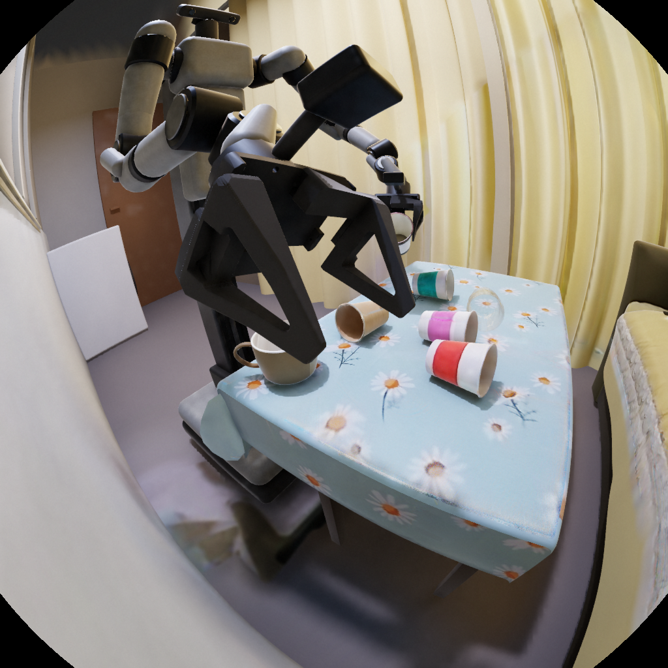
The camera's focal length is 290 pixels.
What depth does the camera see the brown paper cup at (x=357, y=315) at? Use a full sentence.
Answer:
From where the picture was taken, the brown paper cup at (x=357, y=315) is about 0.589m away.
Of the clear tumbler at (x=490, y=303) and the white paper cup at (x=458, y=371), which lies nearer to the camera? Use a full sentence.
Answer:
Checking the clear tumbler at (x=490, y=303) against the white paper cup at (x=458, y=371), the one with less depth is the white paper cup.
In this picture, how far from the camera is the spot at (x=479, y=522)? Use a full sentence.
Answer:
From the viewpoint of this photo, the spot at (x=479, y=522) is 0.221m away.
When you look at this photo, can you tell me which of the two, the spot at (x=141, y=143) or the spot at (x=271, y=61), is positioned farther away from the camera that took it? Use a full sentence.
Answer:
Comparing how far the spot at (x=141, y=143) and the spot at (x=271, y=61) are from the camera, the farther is the spot at (x=271, y=61).
Between the spot at (x=273, y=266) and the spot at (x=115, y=468), how much farther out is the latter? Use a full sentence.
Answer:
The depth of the spot at (x=115, y=468) exceeds that of the spot at (x=273, y=266) by 0.453m.
